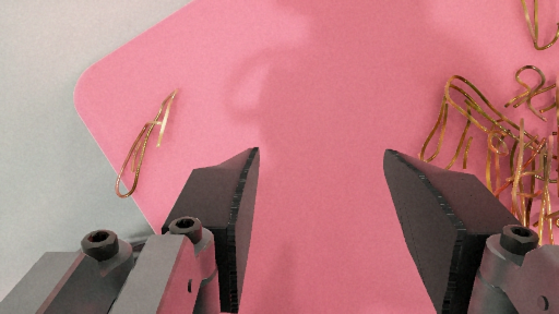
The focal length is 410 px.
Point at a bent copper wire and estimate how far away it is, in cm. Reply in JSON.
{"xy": [504, 131], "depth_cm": 21.3}
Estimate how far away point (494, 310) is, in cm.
6.8
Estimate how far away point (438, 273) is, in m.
0.083
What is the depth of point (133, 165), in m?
0.229
